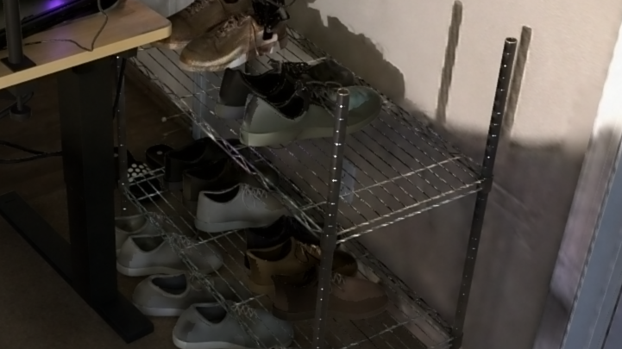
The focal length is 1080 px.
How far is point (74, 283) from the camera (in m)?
2.646
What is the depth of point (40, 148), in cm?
328.5
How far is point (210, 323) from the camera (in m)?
2.538
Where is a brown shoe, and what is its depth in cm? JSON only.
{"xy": [211, 48], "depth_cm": 245.0}
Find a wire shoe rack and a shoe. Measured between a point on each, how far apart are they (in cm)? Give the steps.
Wire shoe rack: at (499, 108), depth ≈ 204.7 cm
Shoe: at (277, 127), depth ≈ 221.1 cm
Gap across the image ≈ 40.8 cm
Depth gap = 221.1 − 204.7 = 16.4 cm
Distance = √(gap across the image² + depth gap²) = √(40.8² + 16.4²) = 44.0 cm
